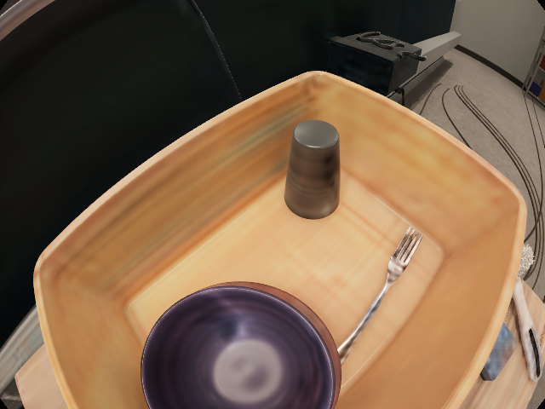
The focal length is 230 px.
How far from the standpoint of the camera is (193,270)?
0.857 ft

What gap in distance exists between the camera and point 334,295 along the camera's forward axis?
9.13 inches

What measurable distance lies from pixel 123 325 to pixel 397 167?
1.233ft

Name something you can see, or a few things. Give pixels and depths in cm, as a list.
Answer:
- steel fork [398, 268]: 23.6 cm
- metal cup [311, 181]: 23.9 cm
- white brush [526, 251]: 16.6 cm

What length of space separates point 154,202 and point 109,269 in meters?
0.095

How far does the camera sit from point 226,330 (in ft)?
0.648

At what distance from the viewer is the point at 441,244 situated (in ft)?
0.790

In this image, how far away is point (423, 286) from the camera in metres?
0.221

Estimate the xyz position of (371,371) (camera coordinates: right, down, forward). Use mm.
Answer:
(96, 162, 167)

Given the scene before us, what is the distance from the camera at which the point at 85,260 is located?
17.3cm

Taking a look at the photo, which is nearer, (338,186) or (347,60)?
(338,186)

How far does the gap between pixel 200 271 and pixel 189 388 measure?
139 mm

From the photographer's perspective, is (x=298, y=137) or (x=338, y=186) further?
(x=338, y=186)

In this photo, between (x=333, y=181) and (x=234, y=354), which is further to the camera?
(x=333, y=181)

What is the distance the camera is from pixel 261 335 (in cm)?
19.7

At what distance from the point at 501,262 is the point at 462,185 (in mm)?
97

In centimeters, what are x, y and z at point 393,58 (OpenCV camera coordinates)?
(31.4, -37.8, 45.5)

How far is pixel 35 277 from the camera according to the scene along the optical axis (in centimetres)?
12.5
